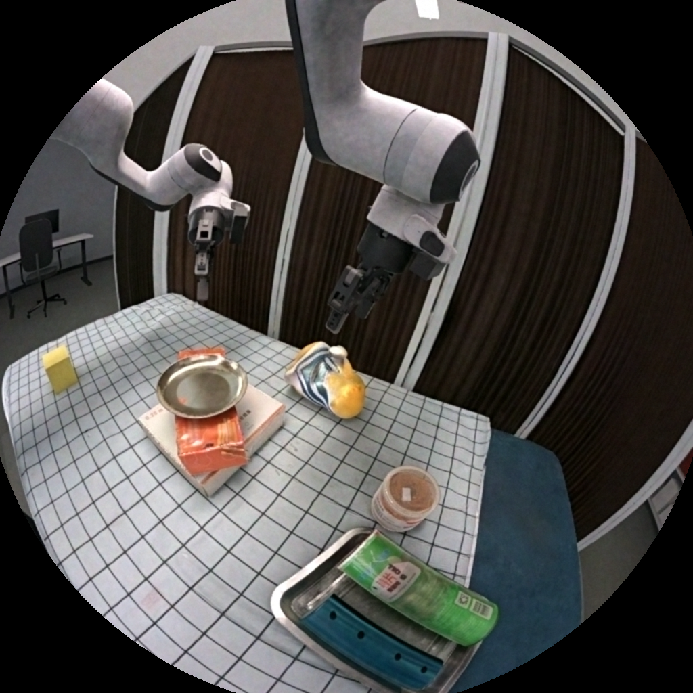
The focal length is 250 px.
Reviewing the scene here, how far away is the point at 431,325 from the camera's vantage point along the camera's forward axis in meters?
0.549

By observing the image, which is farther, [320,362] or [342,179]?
[342,179]

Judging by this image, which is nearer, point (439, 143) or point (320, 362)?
point (439, 143)

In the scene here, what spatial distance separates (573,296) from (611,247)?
0.205 metres

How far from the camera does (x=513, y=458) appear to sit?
1.471ft

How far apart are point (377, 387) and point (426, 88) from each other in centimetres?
77.5

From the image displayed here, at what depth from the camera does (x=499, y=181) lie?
0.386 meters

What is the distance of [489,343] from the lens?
0.577m

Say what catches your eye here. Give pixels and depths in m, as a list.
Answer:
- yellow block (68,375): 0.294 m
- round metal plate (224,384): 0.339 m
- yellow plush toy (322,383): 0.445 m
- dark teal block (335,625): 0.134 m
- green can (438,595): 0.158 m

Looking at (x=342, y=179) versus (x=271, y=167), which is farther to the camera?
(x=271, y=167)

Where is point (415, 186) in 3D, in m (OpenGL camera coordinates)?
(0.061, 0.142, -0.185)

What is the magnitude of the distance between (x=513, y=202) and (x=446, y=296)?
0.919 feet

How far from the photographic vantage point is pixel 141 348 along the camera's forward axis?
48.4 centimetres

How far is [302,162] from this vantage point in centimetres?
61.1

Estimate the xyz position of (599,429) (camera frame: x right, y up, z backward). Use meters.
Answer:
(0.813, -0.267, -0.478)

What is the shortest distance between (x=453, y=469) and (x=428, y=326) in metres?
0.317

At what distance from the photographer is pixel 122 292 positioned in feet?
3.763

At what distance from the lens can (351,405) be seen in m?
0.440
